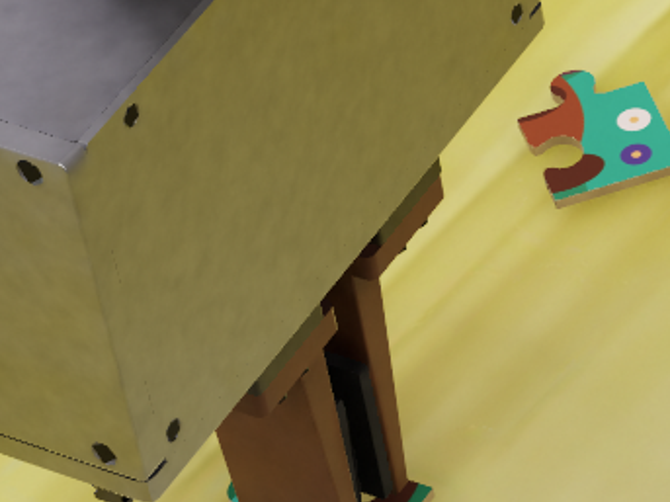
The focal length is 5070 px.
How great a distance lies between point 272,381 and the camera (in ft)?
3.100

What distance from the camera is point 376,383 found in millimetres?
992

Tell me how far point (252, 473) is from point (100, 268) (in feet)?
0.437

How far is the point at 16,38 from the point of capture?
88.6cm

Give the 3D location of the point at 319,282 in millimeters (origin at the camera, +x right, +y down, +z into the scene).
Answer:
(-3, 6, 944)

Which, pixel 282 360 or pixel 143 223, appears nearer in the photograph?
pixel 143 223

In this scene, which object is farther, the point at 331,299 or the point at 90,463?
the point at 331,299

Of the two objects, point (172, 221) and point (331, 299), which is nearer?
point (172, 221)

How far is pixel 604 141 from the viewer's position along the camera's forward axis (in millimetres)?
1088

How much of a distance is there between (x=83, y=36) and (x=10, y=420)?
7.9cm

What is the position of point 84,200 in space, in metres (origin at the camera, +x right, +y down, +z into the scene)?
(-0.043, -0.009, 0.866)

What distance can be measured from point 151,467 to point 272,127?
0.213 feet

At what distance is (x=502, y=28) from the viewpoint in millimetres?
980

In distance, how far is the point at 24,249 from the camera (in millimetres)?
881

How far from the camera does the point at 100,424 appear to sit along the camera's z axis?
905 mm

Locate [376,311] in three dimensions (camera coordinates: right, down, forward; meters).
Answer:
(0.008, 0.012, 0.984)

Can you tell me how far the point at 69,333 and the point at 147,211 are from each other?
0.026 metres

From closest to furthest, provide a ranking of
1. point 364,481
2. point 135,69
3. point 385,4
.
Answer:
point 135,69
point 385,4
point 364,481

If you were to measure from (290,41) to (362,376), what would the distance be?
99 mm

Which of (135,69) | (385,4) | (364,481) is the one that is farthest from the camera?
(364,481)

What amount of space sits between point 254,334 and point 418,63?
2.55 inches

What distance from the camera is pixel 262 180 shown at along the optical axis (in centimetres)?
91.6

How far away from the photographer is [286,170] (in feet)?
3.027
